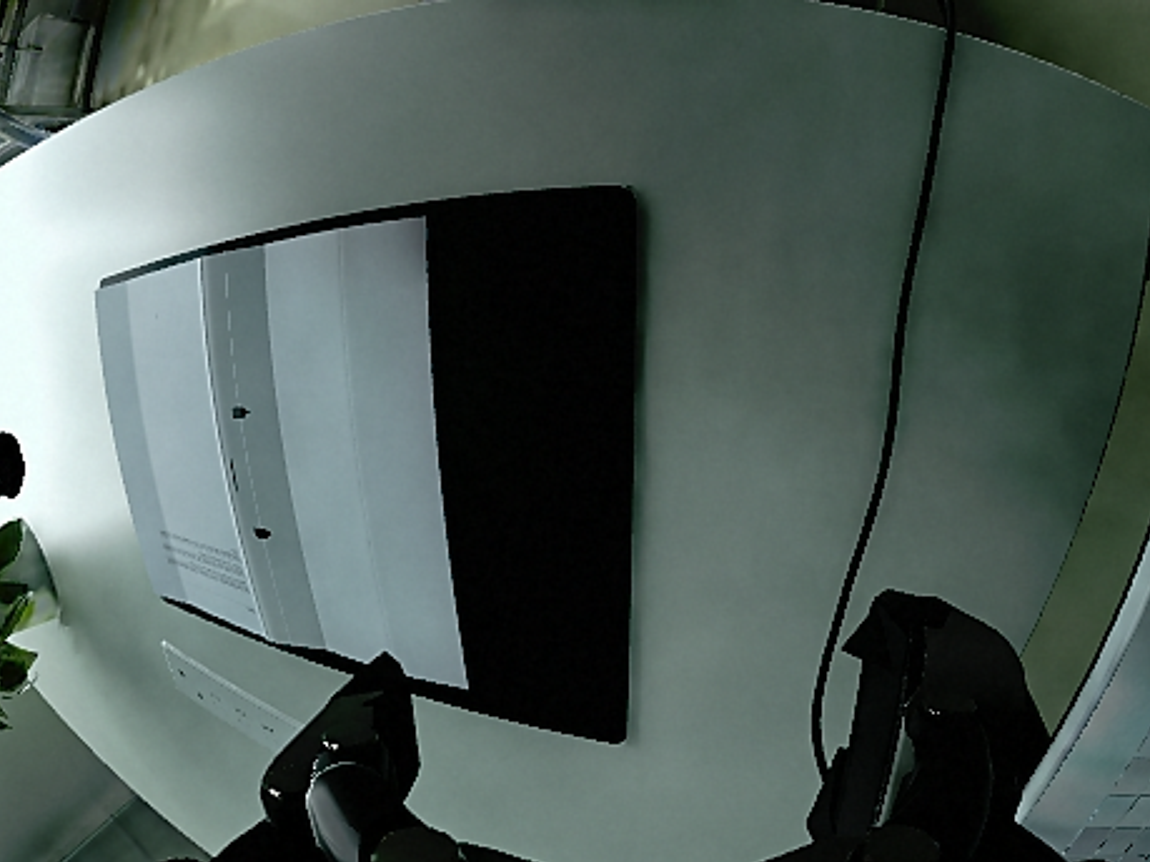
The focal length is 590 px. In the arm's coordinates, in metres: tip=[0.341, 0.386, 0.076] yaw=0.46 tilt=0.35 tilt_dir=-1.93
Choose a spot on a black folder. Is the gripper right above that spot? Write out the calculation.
Black folder: pixel (384, 344)
Going straight down, the gripper lands at: (711, 465)
Gap right in the image ≈ -0.179 m
Gap up in the image ≈ 0.057 m
Image right, in the arm's axes = (cos(yaw), sin(yaw)) = (cos(0.46), sin(0.46)) = (0.896, 0.444)
Image up, in the arm's axes = (-sin(yaw), cos(yaw)) = (-0.444, 0.896)
Move = gap right * image right + gap up * image up = -0.179 * (0.896, 0.444) + 0.057 * (-0.444, 0.896) = (-0.186, -0.028) m
Goal = tip + move = (0.341, 0.386) + (-0.186, -0.028) = (0.155, 0.358) m
Length of the move = sqrt((-0.186)^2 + (-0.028)^2) = 0.188 m
Lined up (within 0.02 m)? 0.188 >= 0.02, so no
